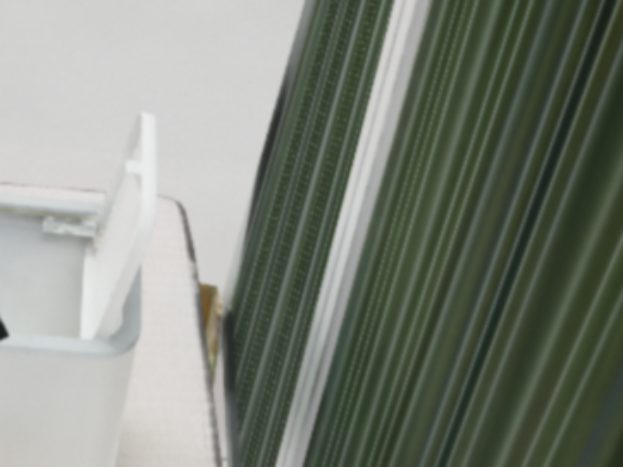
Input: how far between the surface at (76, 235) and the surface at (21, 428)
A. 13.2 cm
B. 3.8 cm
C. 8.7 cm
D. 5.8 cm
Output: A.
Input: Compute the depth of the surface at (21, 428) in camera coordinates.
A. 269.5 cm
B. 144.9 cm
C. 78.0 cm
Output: C.
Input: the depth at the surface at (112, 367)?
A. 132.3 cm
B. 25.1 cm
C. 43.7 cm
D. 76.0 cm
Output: D.
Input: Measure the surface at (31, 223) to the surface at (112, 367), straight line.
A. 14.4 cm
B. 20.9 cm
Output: A.
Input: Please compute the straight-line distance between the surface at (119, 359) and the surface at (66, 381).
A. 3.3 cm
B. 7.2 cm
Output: A.
